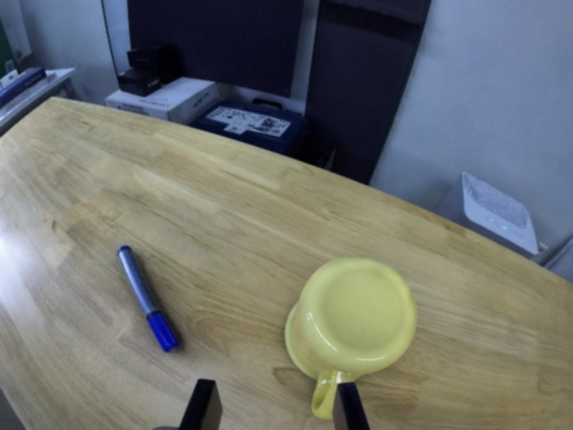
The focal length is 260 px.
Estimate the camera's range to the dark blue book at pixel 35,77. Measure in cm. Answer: Roughly 52.6 centimetres
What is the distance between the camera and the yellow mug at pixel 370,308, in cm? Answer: Roughly 15.4 centimetres
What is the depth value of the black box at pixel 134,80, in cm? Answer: Roughly 74.2 centimetres
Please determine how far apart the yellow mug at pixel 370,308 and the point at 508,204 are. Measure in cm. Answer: Roughly 86.6 centimetres
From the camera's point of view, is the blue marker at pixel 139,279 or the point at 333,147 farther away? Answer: The point at 333,147
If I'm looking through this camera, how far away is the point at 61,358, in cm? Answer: Roughly 16.6 centimetres
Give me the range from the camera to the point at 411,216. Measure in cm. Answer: Roughly 31.8 centimetres
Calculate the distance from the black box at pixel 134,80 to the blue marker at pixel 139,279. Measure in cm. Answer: Roughly 87.5 centimetres
